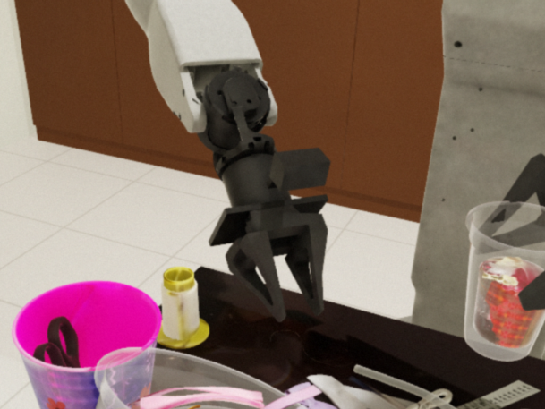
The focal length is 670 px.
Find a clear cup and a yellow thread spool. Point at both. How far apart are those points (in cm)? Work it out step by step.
Clear cup: at (506, 242), depth ~ 48.8 cm
Yellow thread spool: at (183, 286), depth ~ 64.4 cm
Gap across the image ~ 25.3 cm
Depth gap = 64.4 - 48.8 = 15.6 cm
Straight-line distance = sqrt(gap across the image**2 + depth gap**2) = sqrt(25.3**2 + 15.6**2) = 29.7 cm
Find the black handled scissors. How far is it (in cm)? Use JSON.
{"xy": [72, 336], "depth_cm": 49.0}
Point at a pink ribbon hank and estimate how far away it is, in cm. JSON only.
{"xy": [149, 408], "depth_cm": 39.4}
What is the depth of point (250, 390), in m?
0.45
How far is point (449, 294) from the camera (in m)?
0.84
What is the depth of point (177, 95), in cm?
68.0
